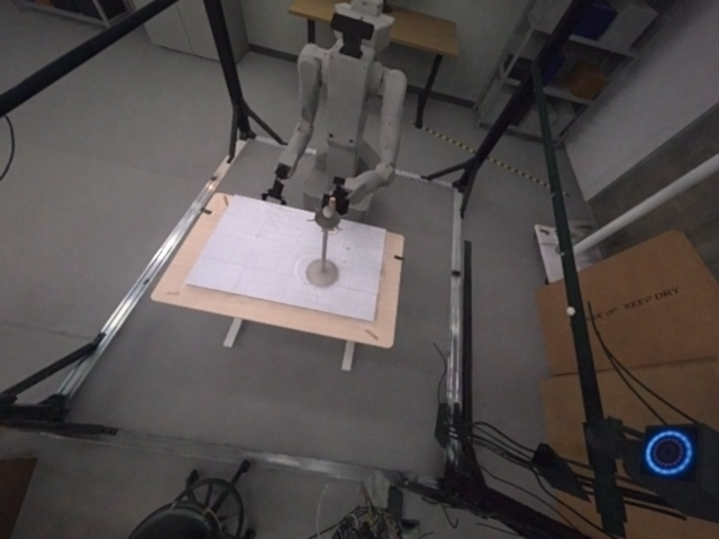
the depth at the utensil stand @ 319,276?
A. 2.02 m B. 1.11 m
B.

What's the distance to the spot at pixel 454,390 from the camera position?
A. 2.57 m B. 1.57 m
B.

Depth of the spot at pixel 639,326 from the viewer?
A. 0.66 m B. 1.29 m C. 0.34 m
B.

